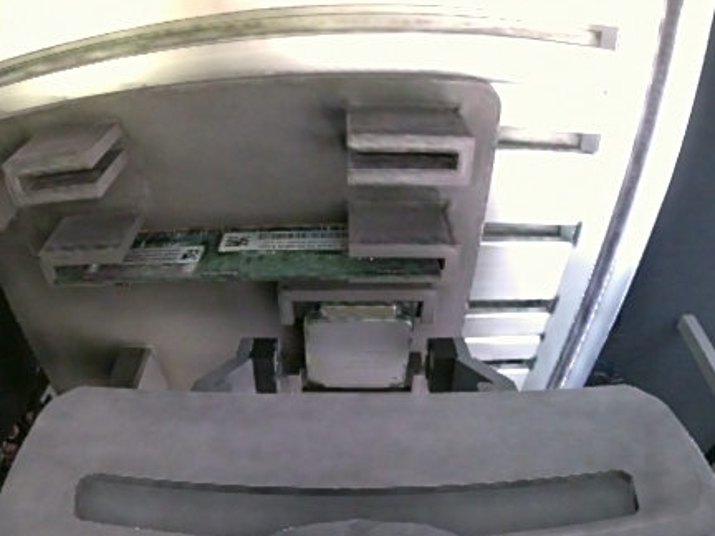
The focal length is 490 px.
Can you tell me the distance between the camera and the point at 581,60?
0.143 metres

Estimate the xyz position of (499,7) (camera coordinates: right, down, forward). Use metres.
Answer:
(0.044, -0.081, 0.134)

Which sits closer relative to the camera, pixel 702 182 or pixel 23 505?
pixel 23 505

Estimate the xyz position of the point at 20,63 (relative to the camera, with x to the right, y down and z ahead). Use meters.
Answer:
(-0.128, -0.082, 0.147)

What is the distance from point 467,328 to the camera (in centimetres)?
22.0

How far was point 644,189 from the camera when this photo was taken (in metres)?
0.173

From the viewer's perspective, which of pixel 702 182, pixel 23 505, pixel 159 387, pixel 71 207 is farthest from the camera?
pixel 702 182

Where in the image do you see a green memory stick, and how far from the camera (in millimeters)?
(288, 257), 159 millimeters

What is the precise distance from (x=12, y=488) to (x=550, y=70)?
0.663 ft

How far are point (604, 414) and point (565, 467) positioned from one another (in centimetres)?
2.8

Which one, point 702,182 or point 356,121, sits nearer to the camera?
point 356,121

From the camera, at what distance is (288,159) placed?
15.9cm

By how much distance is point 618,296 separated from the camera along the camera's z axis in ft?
0.684

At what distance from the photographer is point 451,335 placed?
21.1 centimetres

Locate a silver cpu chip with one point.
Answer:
(369, 339)

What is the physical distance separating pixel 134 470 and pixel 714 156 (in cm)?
139.3

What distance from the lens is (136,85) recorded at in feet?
0.481

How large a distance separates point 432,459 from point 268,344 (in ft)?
0.280

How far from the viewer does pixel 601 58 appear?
14.2 centimetres
